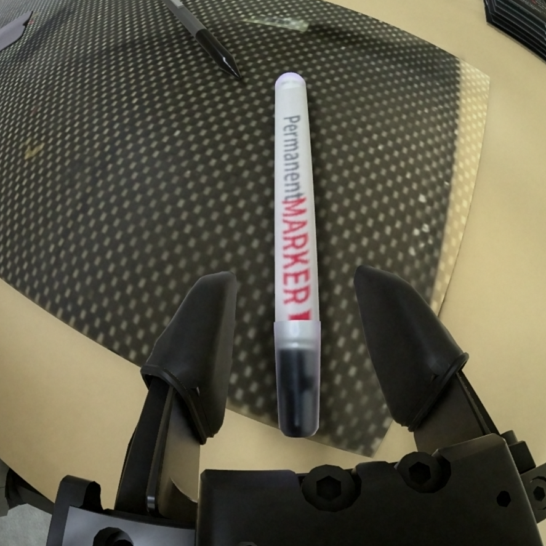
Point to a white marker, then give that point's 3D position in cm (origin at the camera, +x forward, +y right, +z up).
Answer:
(304, 284), at (10.5, 1.0, -0.4)

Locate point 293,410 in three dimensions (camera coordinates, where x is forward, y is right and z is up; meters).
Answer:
(0.095, 0.007, -0.045)

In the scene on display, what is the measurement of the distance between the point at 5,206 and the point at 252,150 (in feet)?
0.458

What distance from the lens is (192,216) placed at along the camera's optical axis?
0.126 m

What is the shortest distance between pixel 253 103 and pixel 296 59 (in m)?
0.045

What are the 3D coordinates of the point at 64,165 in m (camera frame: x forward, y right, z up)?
(0.132, -0.108, 0.056)

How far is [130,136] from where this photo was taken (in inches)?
5.34

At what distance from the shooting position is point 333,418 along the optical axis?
0.108 meters

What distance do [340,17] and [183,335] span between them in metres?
0.226

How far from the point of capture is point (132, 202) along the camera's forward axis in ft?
0.417

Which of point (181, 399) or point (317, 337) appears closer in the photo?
point (181, 399)

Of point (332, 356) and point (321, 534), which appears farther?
point (332, 356)

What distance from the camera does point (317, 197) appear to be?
0.129 meters

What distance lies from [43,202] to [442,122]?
21.6cm

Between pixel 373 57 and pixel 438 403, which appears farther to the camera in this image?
pixel 373 57

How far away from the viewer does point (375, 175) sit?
0.133m

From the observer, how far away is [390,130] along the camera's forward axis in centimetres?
14.0

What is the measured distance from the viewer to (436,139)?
14.0 centimetres
